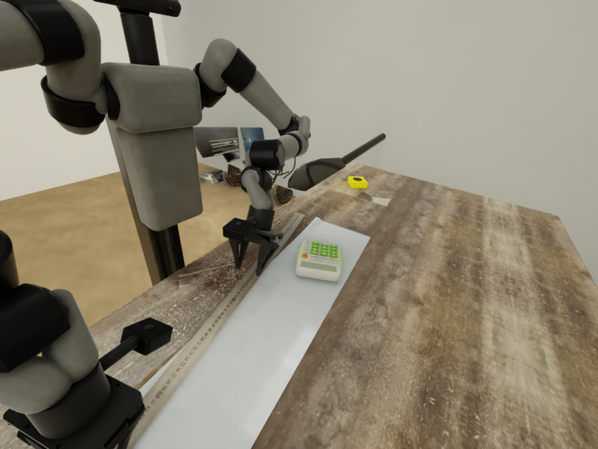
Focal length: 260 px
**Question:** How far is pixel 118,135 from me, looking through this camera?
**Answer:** Approximately 634 millimeters

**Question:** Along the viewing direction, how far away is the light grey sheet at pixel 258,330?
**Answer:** Approximately 494 millimeters

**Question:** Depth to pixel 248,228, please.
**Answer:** Approximately 479 millimeters

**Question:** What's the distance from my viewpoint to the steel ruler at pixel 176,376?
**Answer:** Approximately 410 millimeters

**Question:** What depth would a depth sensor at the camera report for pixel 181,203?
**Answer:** Approximately 769 millimeters

